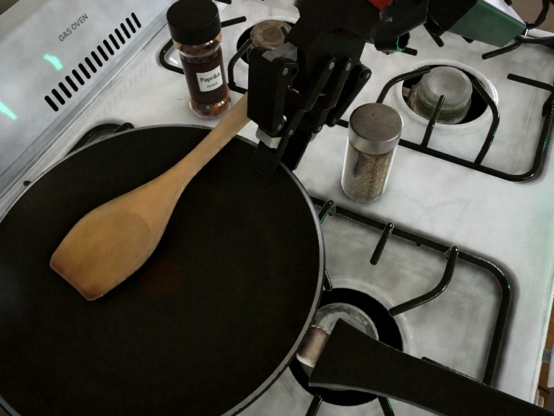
1. Depth to the spice bottle at (366, 175), please.
Options: 0.61 meters | 0.42 meters | 0.90 meters
0.42 meters
2. the depth at the spot at (112, 347)?
Options: 0.12 meters | 0.24 meters | 0.17 meters | 0.36 meters
0.36 meters
3. Tell me the distance between the stove grate at (548, 105) and the spice bottle at (366, 175).
Options: 0.13 meters | 0.48 meters | 0.90 meters | 0.25 meters
0.25 meters
